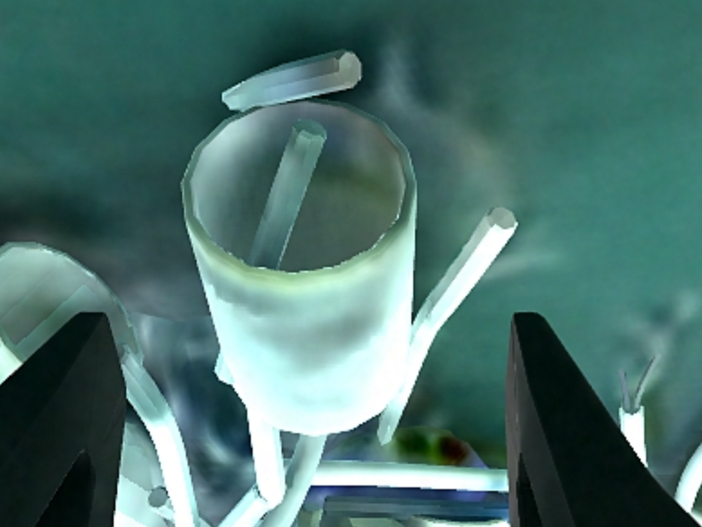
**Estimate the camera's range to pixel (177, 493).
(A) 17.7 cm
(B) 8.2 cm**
A

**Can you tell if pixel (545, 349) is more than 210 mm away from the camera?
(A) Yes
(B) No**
B

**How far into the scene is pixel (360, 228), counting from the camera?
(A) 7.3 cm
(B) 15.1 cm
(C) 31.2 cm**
B

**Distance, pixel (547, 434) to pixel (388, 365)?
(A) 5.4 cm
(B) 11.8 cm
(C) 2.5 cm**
A

